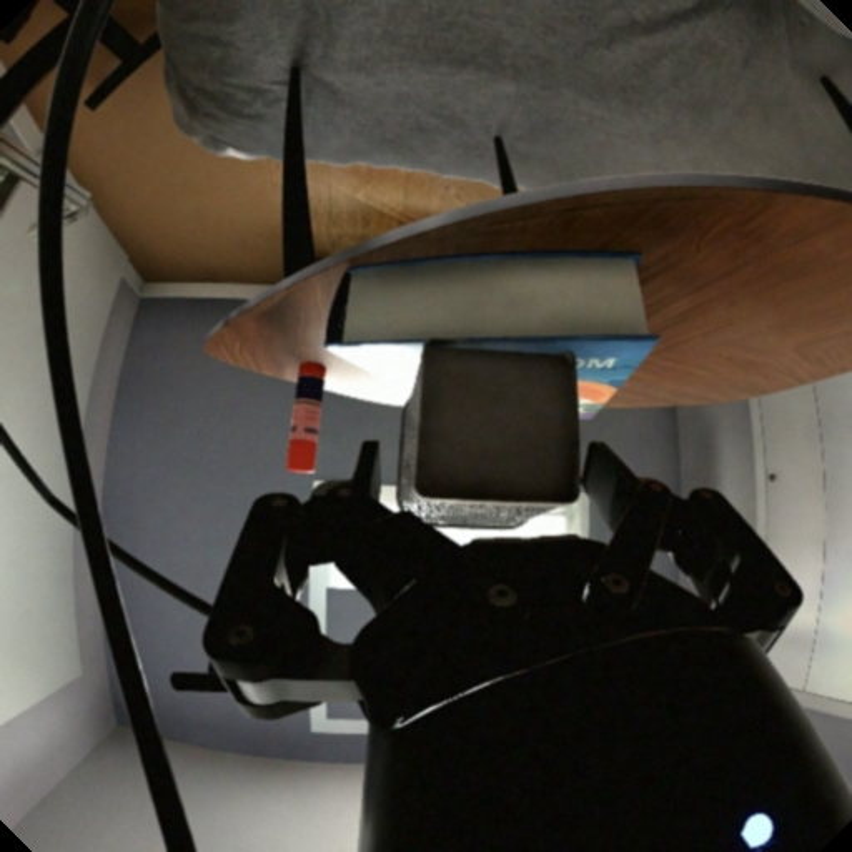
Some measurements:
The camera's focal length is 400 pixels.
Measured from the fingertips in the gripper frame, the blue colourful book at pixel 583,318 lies 2 inches to the right, 2 inches up and 1 inch forward.
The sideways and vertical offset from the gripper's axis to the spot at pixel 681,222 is 4 inches to the right and 4 inches up.
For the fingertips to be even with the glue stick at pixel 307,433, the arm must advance 7 inches.
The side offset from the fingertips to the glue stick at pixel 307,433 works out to 5 inches to the left.
